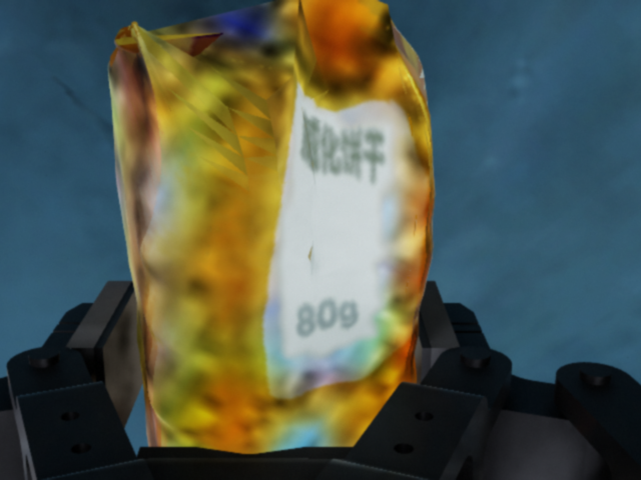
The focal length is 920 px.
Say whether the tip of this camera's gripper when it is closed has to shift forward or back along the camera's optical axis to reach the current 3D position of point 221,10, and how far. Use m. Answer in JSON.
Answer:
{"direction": "forward", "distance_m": 0.039}

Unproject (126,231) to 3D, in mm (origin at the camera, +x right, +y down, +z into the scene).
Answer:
(-35, -2, 165)

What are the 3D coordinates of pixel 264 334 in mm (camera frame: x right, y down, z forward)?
(-9, 16, 155)

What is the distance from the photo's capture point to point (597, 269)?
0.28 meters

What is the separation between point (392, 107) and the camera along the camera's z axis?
0.14 metres

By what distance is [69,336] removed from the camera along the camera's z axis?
0.17 m

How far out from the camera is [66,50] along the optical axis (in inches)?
9.44

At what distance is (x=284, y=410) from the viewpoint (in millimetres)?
159

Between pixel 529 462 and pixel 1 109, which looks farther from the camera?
pixel 1 109

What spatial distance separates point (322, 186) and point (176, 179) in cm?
2.4

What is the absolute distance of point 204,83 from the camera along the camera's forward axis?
14.8 centimetres

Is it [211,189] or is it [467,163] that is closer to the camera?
[211,189]

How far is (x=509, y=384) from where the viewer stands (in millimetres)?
149

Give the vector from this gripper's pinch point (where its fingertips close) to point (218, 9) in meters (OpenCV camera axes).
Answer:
(-0.016, -0.078, 0.039)

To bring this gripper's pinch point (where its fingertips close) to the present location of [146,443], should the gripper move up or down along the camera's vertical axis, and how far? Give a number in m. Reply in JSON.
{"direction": "down", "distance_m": 0.053}

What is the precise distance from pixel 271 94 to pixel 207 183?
1.8 cm

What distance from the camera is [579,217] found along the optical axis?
26.9 centimetres

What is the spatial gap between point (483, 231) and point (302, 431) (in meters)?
0.13

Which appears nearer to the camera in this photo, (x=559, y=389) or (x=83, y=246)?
(x=559, y=389)

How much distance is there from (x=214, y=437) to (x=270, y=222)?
0.04 m

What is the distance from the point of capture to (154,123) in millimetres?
148

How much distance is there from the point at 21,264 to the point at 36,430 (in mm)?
170

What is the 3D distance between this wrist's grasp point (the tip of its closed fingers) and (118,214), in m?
0.09

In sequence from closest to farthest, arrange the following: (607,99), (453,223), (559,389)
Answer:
(559,389), (607,99), (453,223)

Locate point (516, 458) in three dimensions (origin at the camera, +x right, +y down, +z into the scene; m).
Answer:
(0.031, 0.035, 0.148)

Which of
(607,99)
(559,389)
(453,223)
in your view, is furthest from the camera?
(453,223)
